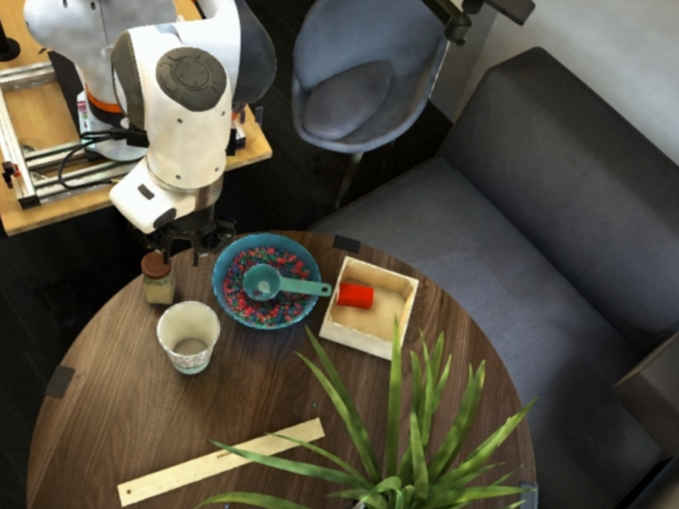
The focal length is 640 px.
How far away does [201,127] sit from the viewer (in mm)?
636

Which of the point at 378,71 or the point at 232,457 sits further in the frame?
the point at 378,71

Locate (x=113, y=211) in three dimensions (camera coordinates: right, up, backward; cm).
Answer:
(-63.7, 12.0, -181.4)

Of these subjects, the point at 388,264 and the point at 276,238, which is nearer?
the point at 276,238

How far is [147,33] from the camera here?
68.2 cm

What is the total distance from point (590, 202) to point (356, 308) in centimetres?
101.5

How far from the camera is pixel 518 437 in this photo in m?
1.047

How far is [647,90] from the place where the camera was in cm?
205.0

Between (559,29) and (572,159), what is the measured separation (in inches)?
24.74

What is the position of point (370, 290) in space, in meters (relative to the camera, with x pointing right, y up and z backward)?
(0.054, -0.062, -1.103)

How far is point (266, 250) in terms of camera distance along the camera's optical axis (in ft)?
3.588

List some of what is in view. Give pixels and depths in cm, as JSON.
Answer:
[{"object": "paper cup", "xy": [181, 322], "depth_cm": 98.8}, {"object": "light wooden strip", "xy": [152, 486], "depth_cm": 91.7}, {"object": "blue bowl", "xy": [279, 240], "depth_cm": 109.1}, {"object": "teal measuring scoop", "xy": [261, 282], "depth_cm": 106.8}, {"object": "green plant", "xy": [439, 491], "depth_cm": 76.9}, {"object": "chair", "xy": [357, 59], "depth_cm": 223.5}]

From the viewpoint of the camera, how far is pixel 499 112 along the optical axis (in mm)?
1944

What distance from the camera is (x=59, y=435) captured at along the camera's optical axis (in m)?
0.934

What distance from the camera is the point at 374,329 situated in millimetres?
1098

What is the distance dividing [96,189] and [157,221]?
771 millimetres

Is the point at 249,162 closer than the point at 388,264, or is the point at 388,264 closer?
the point at 388,264

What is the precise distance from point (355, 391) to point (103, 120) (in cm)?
75.6
